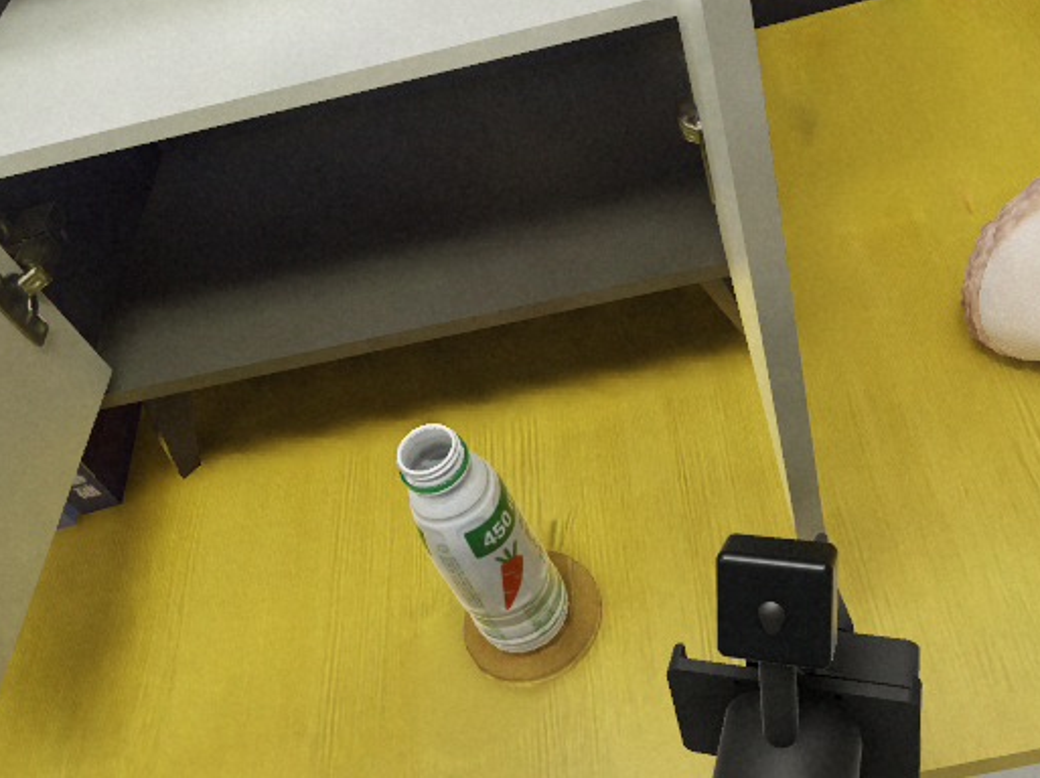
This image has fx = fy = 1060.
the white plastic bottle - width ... 5.9 cm
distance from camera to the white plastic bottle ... 61.7 cm
